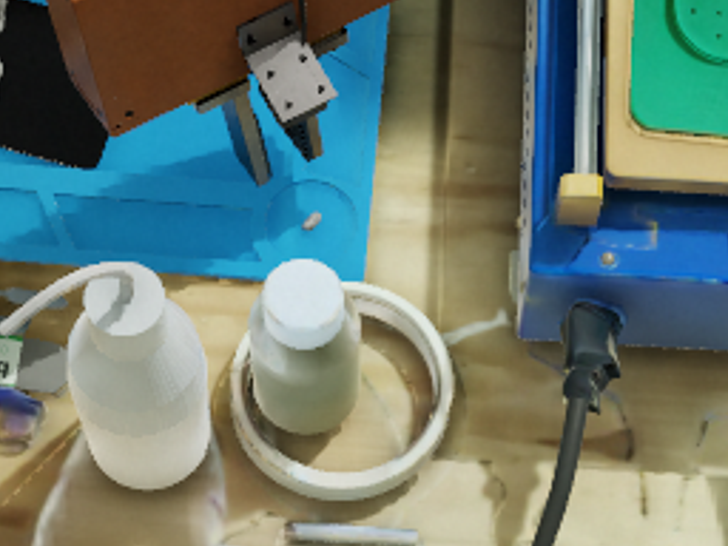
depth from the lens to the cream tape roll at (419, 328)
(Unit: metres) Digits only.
1.42
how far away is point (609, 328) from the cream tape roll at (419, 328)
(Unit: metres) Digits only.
0.10
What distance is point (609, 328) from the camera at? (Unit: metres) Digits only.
1.37
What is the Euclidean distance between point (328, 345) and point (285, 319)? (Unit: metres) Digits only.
0.03
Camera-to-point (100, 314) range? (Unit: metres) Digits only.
1.25
